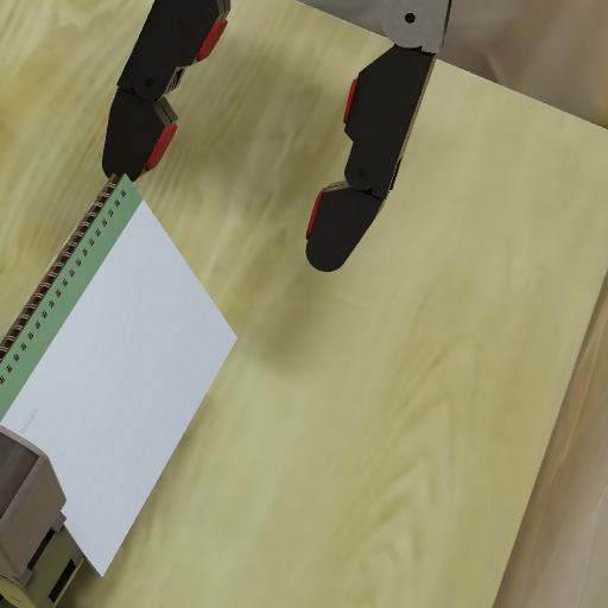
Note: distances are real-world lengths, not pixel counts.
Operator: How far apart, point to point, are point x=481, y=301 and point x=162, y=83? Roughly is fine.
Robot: That's roughly 0.3 m.
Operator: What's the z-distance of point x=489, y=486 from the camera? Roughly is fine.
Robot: Somewhere near 1.4 m.
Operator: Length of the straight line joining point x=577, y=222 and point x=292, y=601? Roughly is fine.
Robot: Roughly 0.4 m.
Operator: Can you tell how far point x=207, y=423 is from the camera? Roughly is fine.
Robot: Roughly 1.4 m.
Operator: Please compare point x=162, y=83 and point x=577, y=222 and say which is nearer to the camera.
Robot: Point x=162, y=83 is closest.
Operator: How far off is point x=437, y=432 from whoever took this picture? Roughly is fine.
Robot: Point x=437, y=432 sits about 1.4 m away.
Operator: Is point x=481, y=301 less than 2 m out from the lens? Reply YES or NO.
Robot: YES
